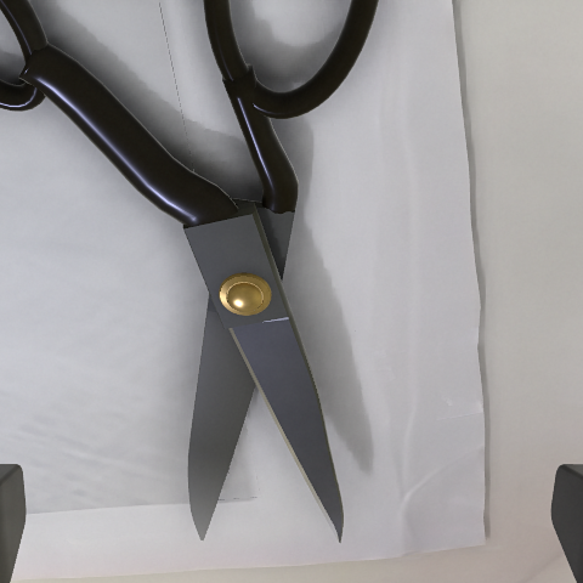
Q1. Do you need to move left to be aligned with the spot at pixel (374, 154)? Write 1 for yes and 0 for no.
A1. 0

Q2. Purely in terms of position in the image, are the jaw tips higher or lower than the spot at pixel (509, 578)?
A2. Higher.

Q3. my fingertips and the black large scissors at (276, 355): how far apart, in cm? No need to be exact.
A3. Roughly 18 cm.

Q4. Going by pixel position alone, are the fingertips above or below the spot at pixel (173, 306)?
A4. Below.

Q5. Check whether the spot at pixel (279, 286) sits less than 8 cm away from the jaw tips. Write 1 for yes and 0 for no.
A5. 0

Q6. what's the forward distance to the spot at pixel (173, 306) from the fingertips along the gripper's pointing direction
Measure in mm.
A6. Roughly 185 mm.

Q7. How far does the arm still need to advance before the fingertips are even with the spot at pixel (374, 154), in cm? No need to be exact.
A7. Roughly 16 cm.

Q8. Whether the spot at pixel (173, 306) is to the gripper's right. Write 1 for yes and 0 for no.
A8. 0

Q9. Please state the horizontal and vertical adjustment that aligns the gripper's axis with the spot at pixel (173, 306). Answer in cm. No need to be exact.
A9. Left by 3 cm / down by 4 cm.

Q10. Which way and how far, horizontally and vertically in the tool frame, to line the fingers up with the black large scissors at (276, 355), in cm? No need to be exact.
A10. Right by 1 cm / down by 5 cm.

